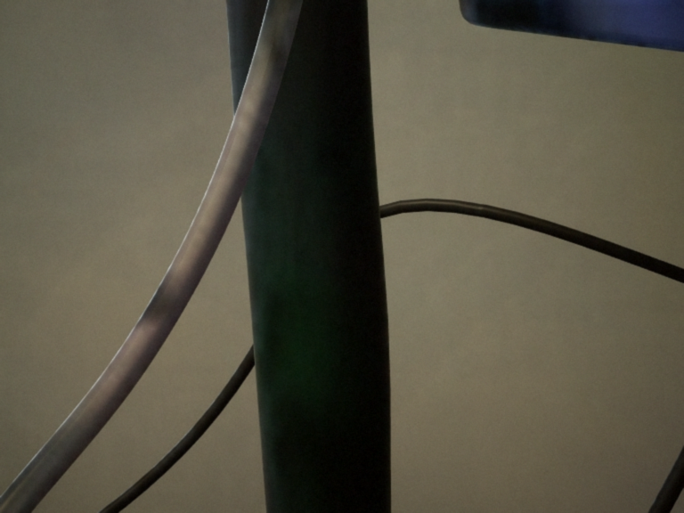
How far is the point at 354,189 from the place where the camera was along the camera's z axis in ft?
1.244

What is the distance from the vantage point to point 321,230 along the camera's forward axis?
0.377m

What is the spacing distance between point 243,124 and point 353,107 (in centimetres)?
4.8

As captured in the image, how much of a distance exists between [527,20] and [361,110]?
0.054m

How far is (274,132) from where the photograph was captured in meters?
0.373

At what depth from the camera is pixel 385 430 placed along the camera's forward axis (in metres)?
0.398

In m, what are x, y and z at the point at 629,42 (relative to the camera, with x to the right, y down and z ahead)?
(0.050, -0.037, 0.311)

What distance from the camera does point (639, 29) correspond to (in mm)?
307

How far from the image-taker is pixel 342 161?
37.6cm

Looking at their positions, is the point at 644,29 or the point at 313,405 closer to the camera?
the point at 644,29

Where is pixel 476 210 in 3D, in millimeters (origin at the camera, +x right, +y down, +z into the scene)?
(37, -13, 496)

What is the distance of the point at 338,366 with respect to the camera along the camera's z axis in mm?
385

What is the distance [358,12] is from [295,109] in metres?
0.025

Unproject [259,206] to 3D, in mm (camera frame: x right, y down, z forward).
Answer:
(-18, -11, 380)

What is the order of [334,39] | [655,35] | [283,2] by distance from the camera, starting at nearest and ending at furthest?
1. [655,35]
2. [283,2]
3. [334,39]

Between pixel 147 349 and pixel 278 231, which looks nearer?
pixel 147 349

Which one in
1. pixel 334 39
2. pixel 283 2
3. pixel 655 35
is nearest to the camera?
pixel 655 35

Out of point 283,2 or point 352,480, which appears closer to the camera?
point 283,2

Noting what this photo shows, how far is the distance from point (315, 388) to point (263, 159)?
0.051 metres

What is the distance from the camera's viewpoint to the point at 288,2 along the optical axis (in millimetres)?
331

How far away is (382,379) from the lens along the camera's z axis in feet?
1.292
